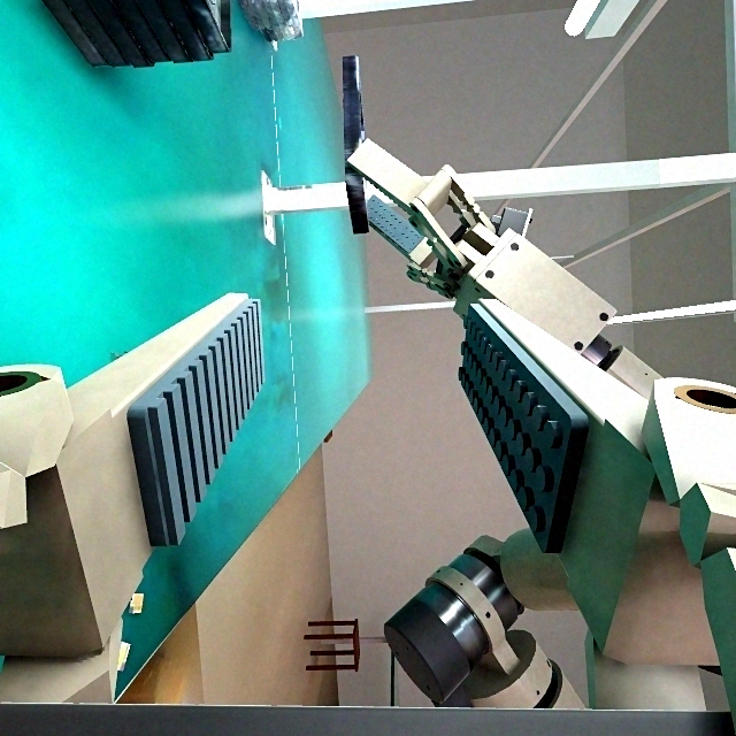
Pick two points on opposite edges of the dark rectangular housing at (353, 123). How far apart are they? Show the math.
Real span: about 13.5 cm
Edges: (350, 55), (358, 234)
Span in the image = sqrt((358 - 350)^2 + (234 - 55)^2) = 179 px
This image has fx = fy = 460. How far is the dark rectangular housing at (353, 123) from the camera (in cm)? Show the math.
Depth = focal length * real span / span in the image = 460 * 13.5 / 179 = 34.7 cm
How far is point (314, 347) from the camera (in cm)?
102.1
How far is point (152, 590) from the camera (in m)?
0.32
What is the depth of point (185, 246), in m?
0.41
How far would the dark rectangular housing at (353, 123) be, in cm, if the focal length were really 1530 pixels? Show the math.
Depth = focal length * real span / span in the image = 1530 * 13.5 / 179 = 115.4 cm
